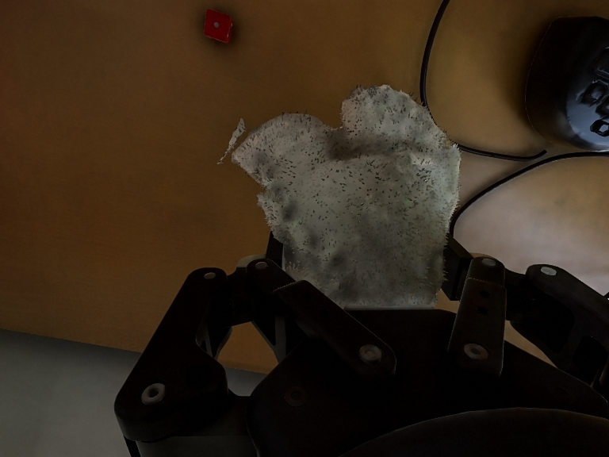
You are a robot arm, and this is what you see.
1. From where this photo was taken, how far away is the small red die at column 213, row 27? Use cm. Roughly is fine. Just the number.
19
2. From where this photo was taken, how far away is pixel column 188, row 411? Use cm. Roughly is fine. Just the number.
7
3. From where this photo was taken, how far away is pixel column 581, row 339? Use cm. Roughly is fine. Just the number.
10
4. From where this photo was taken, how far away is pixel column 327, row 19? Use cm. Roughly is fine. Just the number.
21
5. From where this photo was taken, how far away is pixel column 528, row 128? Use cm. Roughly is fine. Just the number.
24
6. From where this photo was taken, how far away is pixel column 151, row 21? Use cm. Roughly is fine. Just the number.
20
